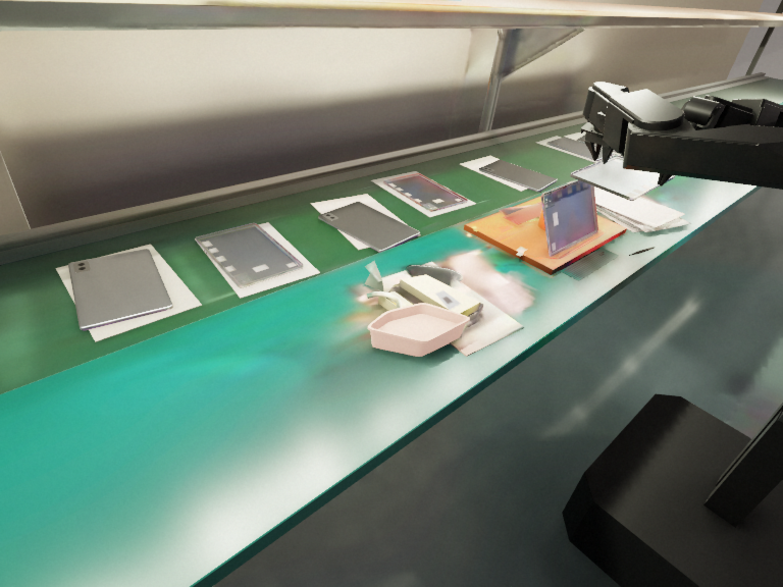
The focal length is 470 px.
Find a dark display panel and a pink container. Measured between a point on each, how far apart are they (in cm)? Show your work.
Dark display panel: pixel (567, 224), depth ≈ 129.2 cm
Pink container: pixel (414, 329), depth ≈ 92.9 cm
Offset in the image plane ≈ 50.5 cm
Depth offset = 129.2 - 92.9 = 36.3 cm
Total distance = √(offset in the image plane² + depth offset²) = √(50.5² + 36.3²) = 62.2 cm
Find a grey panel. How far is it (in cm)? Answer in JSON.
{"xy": [95, 299], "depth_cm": 97.4}
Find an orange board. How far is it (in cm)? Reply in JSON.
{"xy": [539, 257], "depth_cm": 124.3}
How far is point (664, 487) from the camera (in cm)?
131.1
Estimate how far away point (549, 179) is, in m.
1.792
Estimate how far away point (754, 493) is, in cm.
116.6
